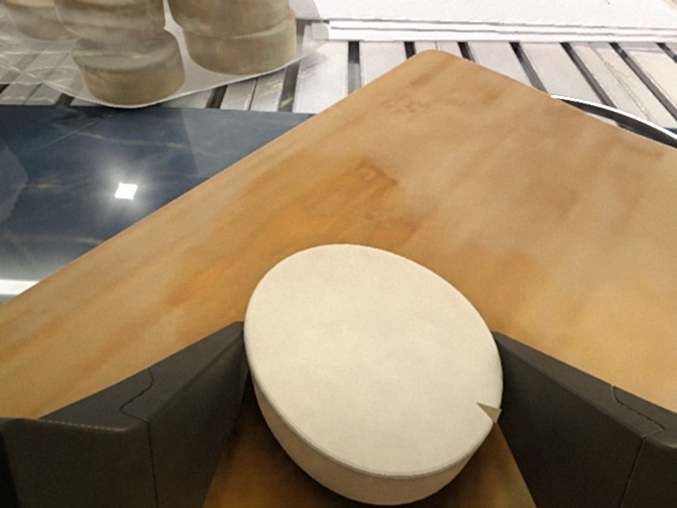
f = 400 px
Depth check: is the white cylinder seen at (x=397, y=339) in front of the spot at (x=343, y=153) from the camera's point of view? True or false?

true

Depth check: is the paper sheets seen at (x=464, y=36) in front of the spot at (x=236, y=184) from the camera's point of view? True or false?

false

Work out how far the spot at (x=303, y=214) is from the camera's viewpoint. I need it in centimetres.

14.9

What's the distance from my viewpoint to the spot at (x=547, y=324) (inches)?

5.0

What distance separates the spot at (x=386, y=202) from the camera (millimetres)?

156

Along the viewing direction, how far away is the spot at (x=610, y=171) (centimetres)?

17.6

